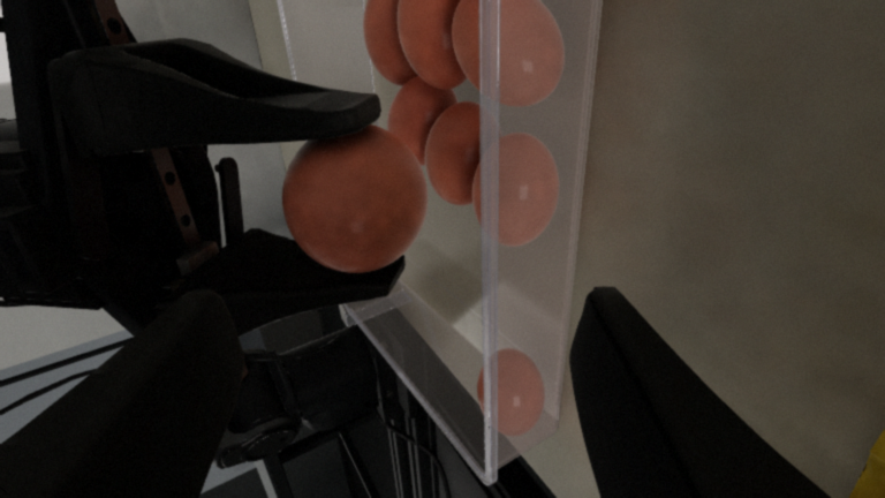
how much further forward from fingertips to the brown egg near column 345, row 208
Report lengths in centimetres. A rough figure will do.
3 centimetres.
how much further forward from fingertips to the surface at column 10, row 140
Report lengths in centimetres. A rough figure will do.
7 centimetres.
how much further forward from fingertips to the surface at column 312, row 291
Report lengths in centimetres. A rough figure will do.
4 centimetres.
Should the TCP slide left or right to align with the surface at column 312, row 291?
Left.
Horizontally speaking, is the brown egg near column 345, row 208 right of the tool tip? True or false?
False.
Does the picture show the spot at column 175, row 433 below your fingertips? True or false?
True.
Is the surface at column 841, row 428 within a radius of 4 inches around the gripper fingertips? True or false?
False.
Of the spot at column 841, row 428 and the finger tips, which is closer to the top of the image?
The finger tips.
